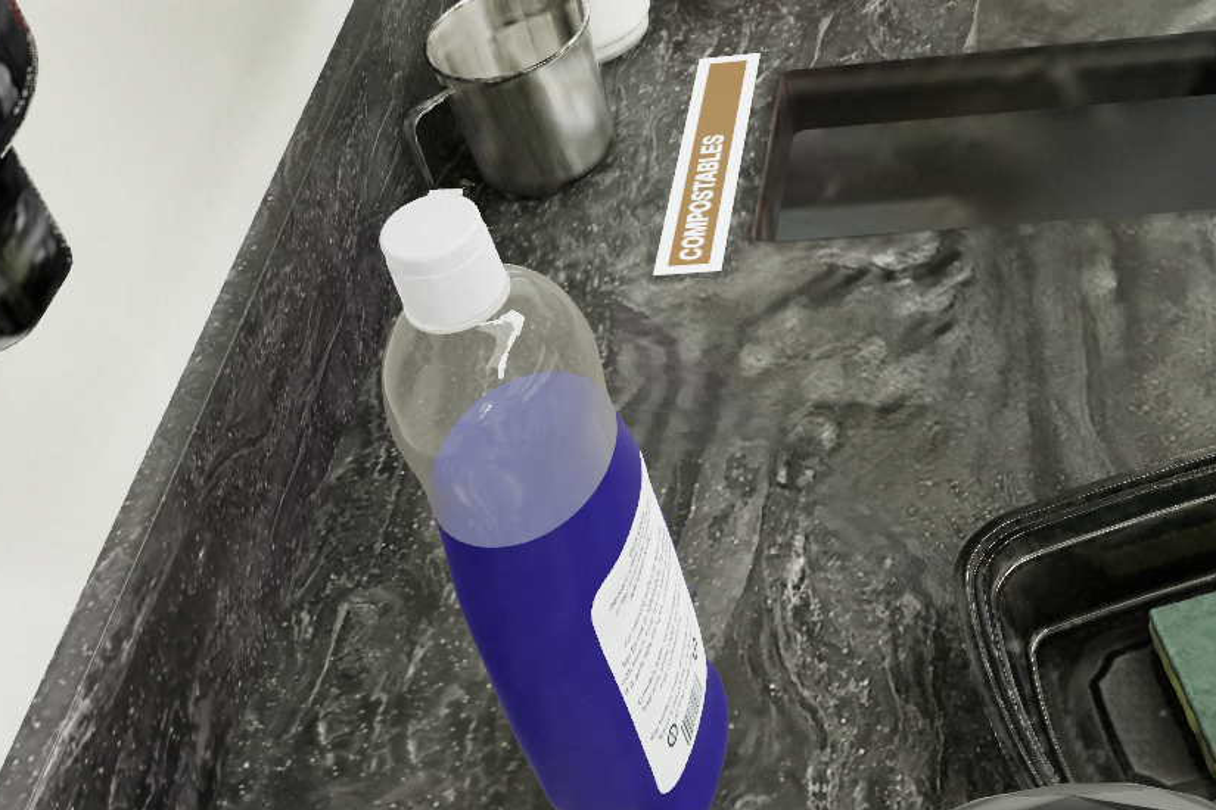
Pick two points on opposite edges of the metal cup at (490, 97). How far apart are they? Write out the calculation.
Actual size ≈ 9.4 cm
Edge pixels: (426, 97), (605, 97)
Size in pixels = 605 − 426 = 179 px
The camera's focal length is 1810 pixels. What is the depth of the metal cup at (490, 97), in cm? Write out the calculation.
Depth = focal length × actual size / size in pixels = 1810 × 9.4 / 179 = 95.1 cm
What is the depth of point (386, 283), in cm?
90.9
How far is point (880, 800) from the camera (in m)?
0.66
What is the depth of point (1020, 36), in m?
0.96
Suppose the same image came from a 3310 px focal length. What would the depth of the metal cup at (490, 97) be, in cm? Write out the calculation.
Depth = focal length × actual size / size in pixels = 3310 × 9.4 / 179 = 173.8 cm
